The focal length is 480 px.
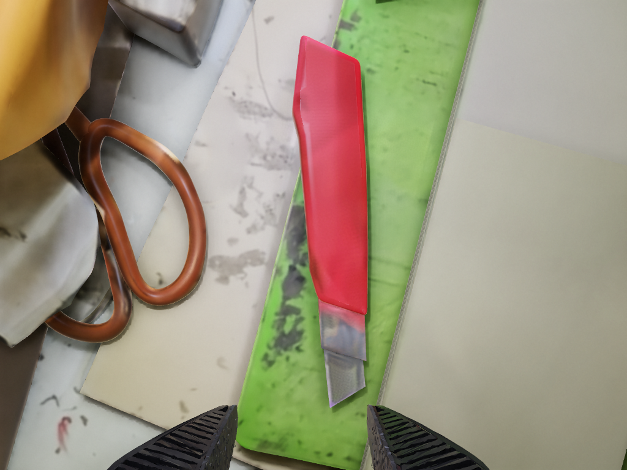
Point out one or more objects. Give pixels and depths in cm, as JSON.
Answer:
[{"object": "brown handled scissors", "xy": [95, 183], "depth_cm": 22.6}, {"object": "red utility knife", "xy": [329, 194], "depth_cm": 21.8}]

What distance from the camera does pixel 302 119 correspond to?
0.707ft

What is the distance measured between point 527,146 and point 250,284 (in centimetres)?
15.4

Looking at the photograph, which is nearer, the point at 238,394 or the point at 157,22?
the point at 157,22

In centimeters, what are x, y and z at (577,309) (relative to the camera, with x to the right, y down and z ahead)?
(13.1, 3.7, 23.6)

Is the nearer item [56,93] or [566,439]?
[56,93]

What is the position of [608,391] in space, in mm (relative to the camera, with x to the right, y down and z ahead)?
(148, 79, 240)

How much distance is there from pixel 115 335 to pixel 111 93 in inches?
4.89

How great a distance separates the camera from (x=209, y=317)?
248mm

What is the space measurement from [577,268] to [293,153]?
0.153 m

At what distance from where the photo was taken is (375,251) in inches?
9.29

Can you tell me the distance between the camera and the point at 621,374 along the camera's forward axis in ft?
0.786

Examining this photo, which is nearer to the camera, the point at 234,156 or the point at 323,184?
the point at 323,184

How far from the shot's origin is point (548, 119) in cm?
23.3

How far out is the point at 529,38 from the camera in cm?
23.0

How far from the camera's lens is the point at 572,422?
0.239 meters

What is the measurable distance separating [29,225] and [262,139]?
0.392 ft

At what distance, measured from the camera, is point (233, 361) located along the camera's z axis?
25.0cm
